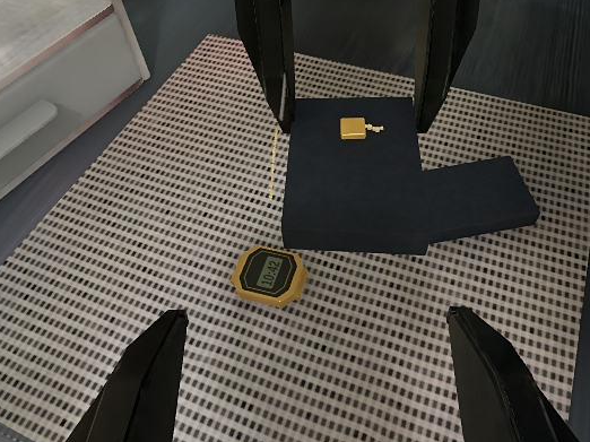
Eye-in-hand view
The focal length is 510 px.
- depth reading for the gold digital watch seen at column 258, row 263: 11 inches
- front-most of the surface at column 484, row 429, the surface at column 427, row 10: the surface at column 484, row 429
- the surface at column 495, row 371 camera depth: 4 inches
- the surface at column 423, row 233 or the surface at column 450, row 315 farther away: the surface at column 423, row 233
